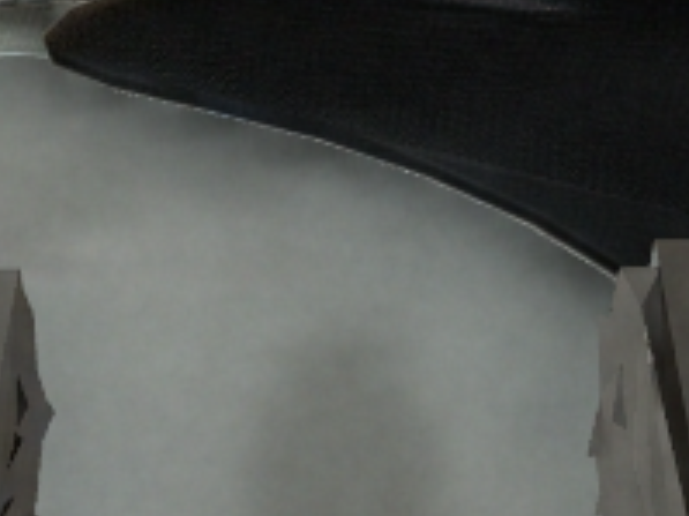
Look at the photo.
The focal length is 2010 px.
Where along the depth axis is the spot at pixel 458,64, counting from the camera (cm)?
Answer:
14.8 cm
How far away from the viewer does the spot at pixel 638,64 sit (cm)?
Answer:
14.9 cm
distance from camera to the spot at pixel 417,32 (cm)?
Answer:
14.8 cm
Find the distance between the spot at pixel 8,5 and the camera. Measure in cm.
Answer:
15.1 cm
